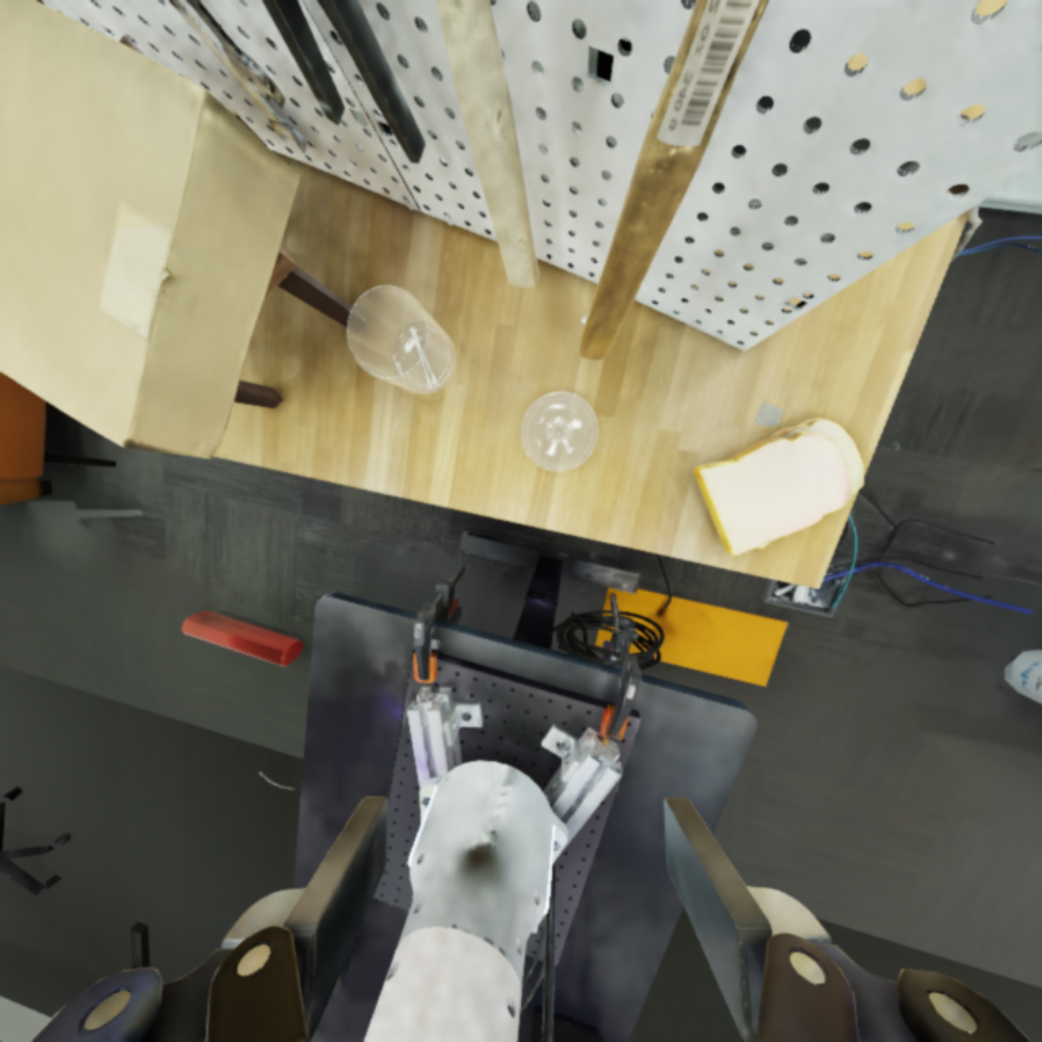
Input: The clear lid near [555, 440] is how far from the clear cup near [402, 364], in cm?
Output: 21.5 centimetres.
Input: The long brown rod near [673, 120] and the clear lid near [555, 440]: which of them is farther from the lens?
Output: The clear lid.
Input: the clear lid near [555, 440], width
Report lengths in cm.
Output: 9.2 centimetres.
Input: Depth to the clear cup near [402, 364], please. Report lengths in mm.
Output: 415 millimetres.
